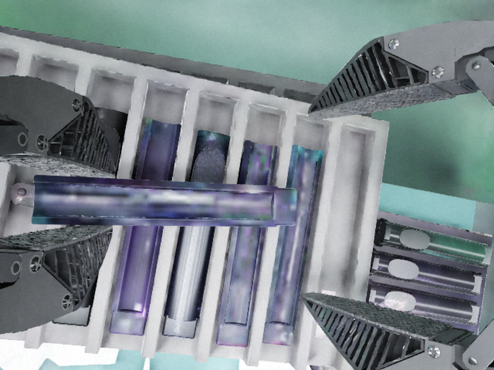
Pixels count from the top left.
So is the slim cylinder at (431, 244) left of the fingers, or right of them?
Right.
From the gripper's perspective, how far above or below its aim is the slim cylinder at (431, 244), in m? No need to be exact.
0.05m down.
how far in front of the tool tip is the slim cylinder at (431, 244), along the approach
(in m) No need to be exact.
0.27m.
